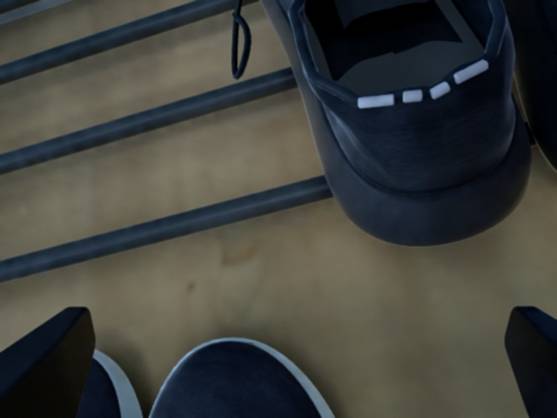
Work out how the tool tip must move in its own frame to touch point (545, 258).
right by 0.126 m; down by 0.063 m; forward by 0.126 m
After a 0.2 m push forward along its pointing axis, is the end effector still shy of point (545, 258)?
no
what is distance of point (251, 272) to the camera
0.283 m
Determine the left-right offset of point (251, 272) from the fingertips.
left by 0.020 m
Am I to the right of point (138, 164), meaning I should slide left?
yes
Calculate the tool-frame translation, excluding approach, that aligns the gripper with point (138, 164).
left by 0.096 m; down by 0.053 m
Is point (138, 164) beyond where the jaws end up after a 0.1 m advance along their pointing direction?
yes
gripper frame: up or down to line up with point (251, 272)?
down
